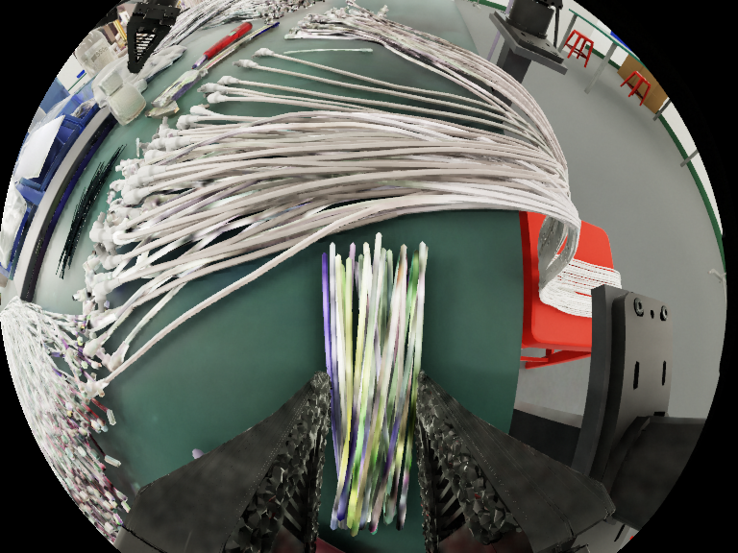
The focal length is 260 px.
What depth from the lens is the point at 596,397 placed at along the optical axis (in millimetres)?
84

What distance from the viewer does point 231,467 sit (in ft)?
0.11

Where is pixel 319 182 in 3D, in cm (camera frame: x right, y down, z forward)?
(-2.1, -4.0, 10.4)

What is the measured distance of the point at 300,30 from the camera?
205 mm

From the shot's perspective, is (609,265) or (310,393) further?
(609,265)

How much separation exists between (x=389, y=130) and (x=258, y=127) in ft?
0.24

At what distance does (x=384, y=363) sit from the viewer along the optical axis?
89mm

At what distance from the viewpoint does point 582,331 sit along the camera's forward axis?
0.38 m

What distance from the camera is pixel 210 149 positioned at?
11.6cm

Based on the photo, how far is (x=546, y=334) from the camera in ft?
1.25

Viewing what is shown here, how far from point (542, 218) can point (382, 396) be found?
54.7 cm

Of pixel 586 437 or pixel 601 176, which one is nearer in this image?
pixel 586 437

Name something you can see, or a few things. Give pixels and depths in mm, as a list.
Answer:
- white cable (402, 106): 142 mm

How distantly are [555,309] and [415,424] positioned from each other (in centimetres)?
46.1

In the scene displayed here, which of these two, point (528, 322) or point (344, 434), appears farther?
point (528, 322)

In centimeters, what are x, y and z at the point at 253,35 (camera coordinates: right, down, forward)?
(-15.8, -33.0, 21.2)

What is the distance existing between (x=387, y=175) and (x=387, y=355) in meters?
0.07

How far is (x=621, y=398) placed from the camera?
70 mm
